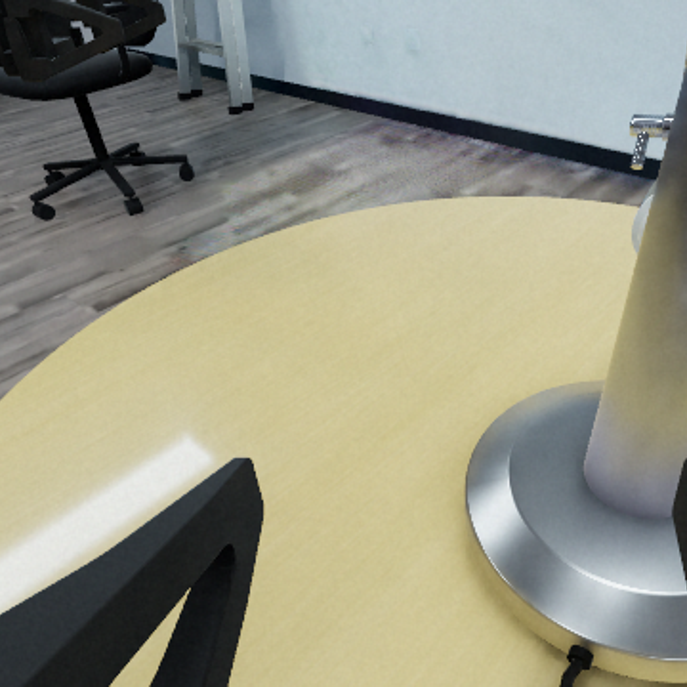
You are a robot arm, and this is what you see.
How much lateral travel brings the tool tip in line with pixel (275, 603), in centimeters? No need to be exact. 8 to the left
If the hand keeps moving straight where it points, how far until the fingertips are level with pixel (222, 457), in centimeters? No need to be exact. 16
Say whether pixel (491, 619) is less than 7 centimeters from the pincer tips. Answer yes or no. No.
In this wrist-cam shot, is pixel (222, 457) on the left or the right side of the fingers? left
